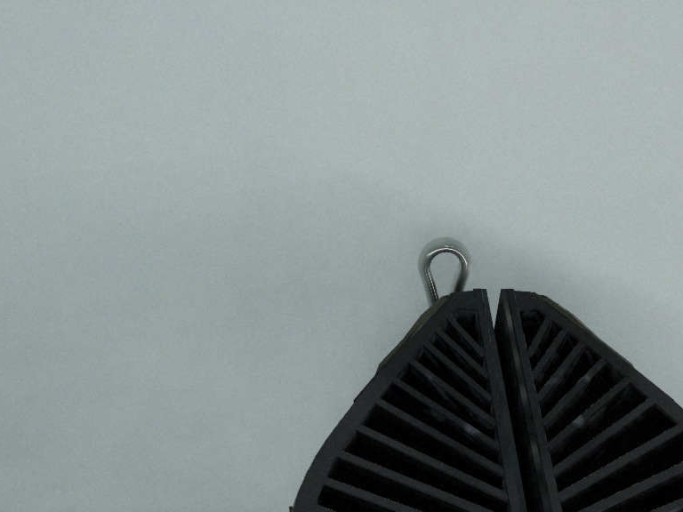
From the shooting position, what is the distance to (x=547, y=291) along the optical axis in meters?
0.159

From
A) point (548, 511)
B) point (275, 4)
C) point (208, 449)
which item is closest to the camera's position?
point (548, 511)

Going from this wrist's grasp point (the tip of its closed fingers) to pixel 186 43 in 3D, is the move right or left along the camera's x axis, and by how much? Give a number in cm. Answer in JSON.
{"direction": "left", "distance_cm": 4.3}

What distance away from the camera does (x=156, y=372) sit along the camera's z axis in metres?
0.167

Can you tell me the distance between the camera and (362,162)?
0.151 meters

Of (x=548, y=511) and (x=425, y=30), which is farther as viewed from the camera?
(x=425, y=30)

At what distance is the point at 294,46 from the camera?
145mm

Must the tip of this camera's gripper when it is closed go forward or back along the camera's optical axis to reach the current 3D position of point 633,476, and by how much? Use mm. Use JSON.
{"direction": "back", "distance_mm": 29}

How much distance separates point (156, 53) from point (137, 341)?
0.188 ft

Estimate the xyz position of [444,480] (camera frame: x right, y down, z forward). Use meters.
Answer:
(0.011, 0.024, 0.088)

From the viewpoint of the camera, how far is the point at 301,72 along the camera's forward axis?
0.480 feet

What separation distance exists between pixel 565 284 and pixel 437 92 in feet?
0.148

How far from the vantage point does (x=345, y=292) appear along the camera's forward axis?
160mm

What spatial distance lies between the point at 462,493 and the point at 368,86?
8.2 centimetres

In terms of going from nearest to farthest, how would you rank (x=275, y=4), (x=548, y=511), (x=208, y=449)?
1. (x=548, y=511)
2. (x=275, y=4)
3. (x=208, y=449)

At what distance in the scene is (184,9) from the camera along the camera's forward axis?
0.471 ft

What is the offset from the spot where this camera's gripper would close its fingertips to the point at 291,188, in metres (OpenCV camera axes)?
(-0.025, -0.027, 0.034)

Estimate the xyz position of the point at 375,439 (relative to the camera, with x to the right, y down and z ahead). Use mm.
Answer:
(4, 21, 91)

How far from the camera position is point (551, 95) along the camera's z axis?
14.6 cm

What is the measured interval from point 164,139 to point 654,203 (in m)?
0.092

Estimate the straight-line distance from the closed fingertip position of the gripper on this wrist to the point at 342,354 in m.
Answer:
0.048

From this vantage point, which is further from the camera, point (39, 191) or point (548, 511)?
point (39, 191)

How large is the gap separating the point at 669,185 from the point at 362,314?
6.3 cm

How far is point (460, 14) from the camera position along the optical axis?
0.467ft

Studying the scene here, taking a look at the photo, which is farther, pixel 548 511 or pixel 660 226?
pixel 660 226

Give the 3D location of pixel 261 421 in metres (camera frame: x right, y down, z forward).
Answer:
(-0.017, 0.035, 0.170)

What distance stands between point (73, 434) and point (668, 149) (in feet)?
0.433
